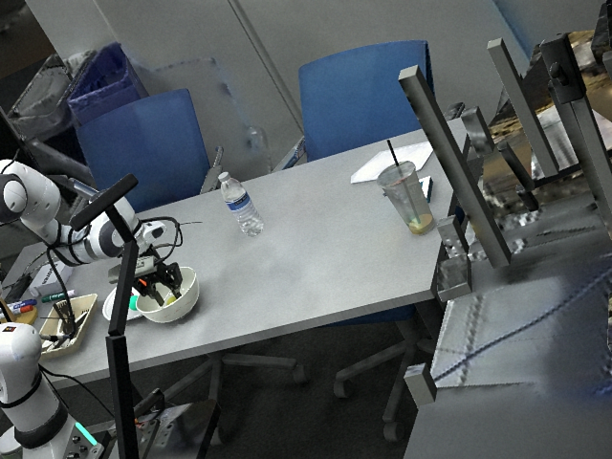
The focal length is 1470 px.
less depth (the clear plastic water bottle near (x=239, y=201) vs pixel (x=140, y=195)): clear plastic water bottle near (x=239, y=201)
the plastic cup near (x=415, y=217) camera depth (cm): 352
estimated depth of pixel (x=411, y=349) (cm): 431
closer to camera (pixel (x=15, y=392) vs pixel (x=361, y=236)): pixel (x=15, y=392)
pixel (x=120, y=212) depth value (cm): 358
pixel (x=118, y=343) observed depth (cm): 281
